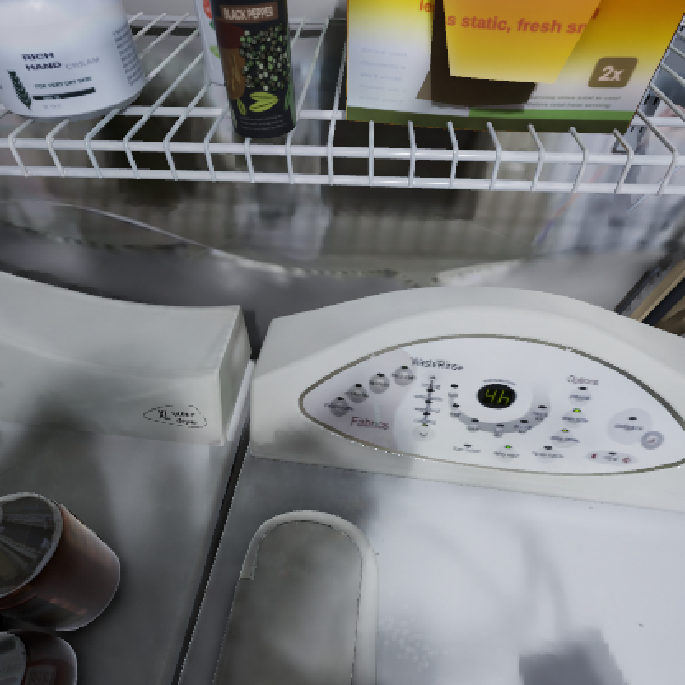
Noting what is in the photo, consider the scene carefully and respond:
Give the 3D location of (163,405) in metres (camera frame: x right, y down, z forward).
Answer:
(-0.186, 0.066, 0.471)

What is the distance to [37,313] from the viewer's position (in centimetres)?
47.9

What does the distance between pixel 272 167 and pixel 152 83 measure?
175 millimetres

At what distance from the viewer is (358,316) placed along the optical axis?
43.4 centimetres

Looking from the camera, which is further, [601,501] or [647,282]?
[647,282]

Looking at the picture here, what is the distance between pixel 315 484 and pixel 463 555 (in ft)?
0.492

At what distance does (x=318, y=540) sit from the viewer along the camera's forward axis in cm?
41.0

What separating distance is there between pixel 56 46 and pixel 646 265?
2.593 ft

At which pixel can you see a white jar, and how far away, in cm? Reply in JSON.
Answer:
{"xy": [51, 40], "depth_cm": 25.9}

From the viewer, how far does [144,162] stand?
24.84 inches

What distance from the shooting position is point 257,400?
445 mm

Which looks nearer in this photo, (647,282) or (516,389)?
(516,389)

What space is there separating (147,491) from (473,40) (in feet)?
1.507

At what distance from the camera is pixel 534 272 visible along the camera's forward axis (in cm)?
73.6

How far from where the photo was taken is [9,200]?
27.28 inches

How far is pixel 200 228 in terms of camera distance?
71.2 cm

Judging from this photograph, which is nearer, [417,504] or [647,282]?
[417,504]

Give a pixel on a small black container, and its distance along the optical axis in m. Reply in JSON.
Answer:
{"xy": [242, 20], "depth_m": 0.225}

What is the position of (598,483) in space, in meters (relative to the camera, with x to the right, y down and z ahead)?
(0.241, 0.132, 0.436)

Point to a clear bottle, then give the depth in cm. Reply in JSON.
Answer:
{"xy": [13, 539], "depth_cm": 28.3}
